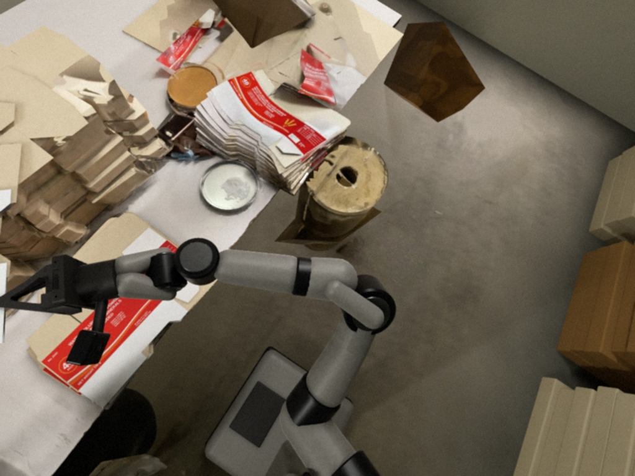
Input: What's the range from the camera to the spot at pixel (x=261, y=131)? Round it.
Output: 81 centimeters
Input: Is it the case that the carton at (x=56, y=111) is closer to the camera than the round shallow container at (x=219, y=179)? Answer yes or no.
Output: yes
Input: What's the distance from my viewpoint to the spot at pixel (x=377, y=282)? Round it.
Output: 51 centimeters
